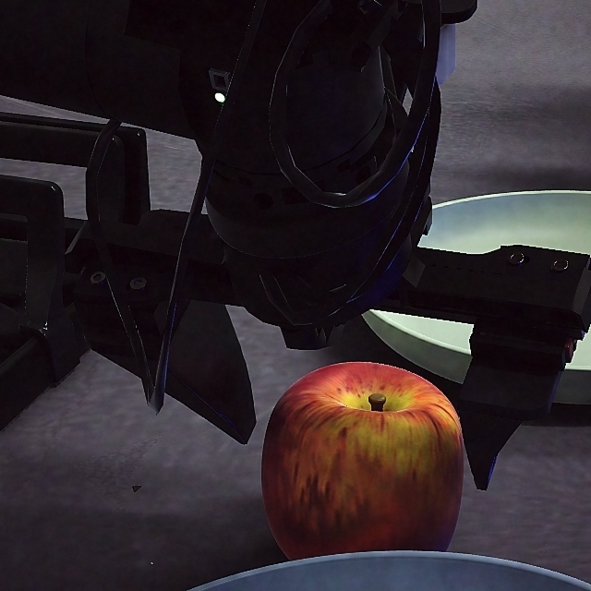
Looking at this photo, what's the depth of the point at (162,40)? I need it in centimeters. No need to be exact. 63cm
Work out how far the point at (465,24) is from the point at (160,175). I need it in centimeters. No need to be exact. 31cm
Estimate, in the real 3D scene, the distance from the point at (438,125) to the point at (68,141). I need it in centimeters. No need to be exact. 36cm
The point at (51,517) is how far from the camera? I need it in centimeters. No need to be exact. 83cm
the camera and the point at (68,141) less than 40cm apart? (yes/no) no
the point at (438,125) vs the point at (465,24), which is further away the point at (465,24)
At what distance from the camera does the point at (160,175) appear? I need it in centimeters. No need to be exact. 116cm
